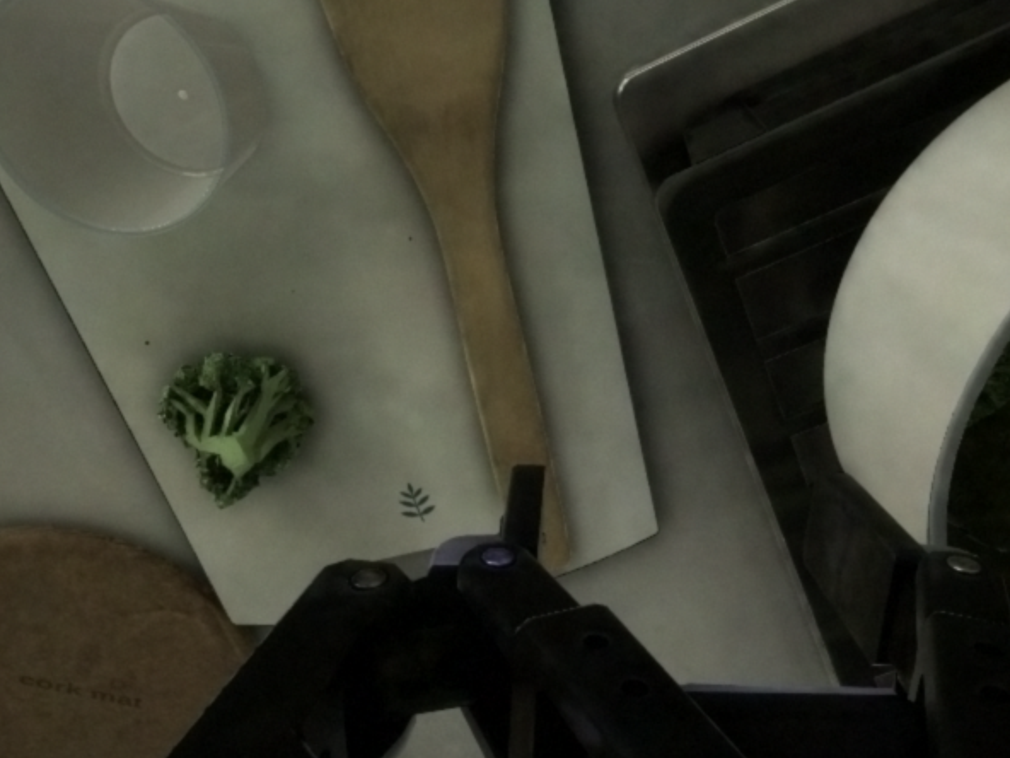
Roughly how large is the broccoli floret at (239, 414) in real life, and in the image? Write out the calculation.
Physical span ≈ 5.7 cm
Edge pixels: (206, 356), (275, 476)
Apparent span = √((275 - 206)² + (476 - 356)²) = 138 px
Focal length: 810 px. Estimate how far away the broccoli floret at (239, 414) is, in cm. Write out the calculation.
Depth = focal length · physical span / apparent span = 810 · 5.7 / 138 = 33.5 cm
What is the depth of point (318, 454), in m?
0.35
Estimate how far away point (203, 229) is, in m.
0.31
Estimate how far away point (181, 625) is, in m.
0.39
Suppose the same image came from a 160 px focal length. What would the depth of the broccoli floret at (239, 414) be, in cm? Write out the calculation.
Depth = focal length · physical span / apparent span = 160 · 5.7 / 138 = 6.6 cm
